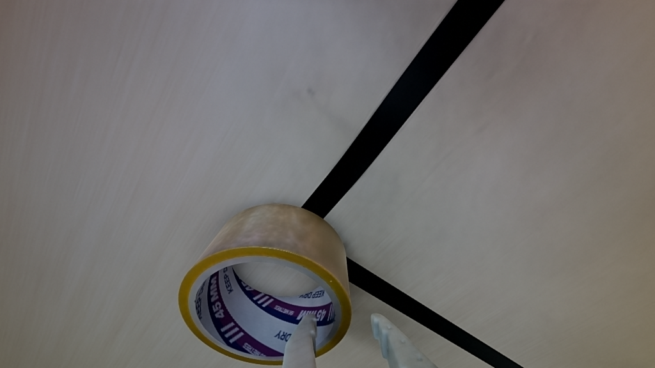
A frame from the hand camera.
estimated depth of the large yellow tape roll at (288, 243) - 4.2 in
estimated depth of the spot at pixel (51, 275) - 6.6 in
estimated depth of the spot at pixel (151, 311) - 7.2 in
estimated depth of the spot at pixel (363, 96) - 4.5 in
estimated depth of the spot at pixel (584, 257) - 6.2 in
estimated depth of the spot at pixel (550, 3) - 3.9 in
